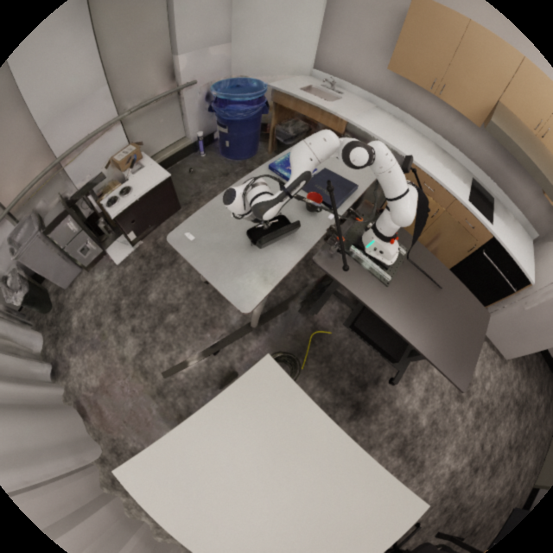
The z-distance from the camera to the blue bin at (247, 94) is 170 centimeters.
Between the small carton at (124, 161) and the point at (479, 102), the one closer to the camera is the point at (479, 102).
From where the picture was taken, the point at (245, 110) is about 185 centimeters away.
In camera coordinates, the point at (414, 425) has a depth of 152 centimeters.
